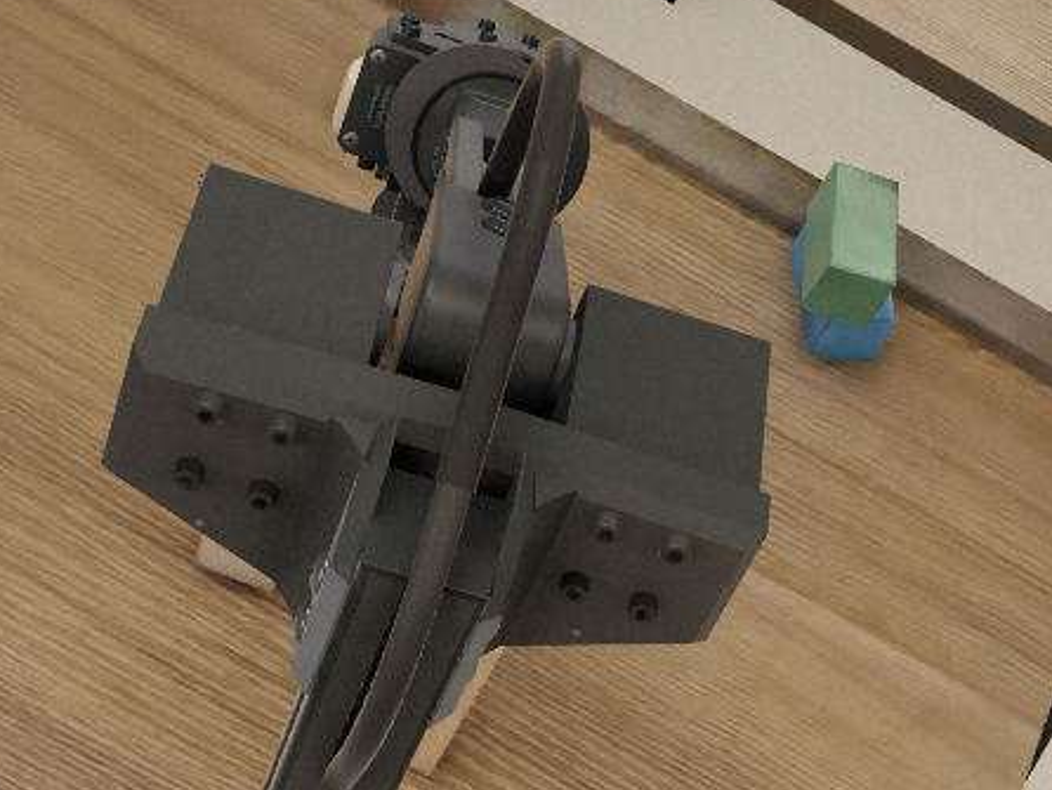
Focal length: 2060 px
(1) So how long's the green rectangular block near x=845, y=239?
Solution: 7 cm end to end.
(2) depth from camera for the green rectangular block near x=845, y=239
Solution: It's 85 cm away.
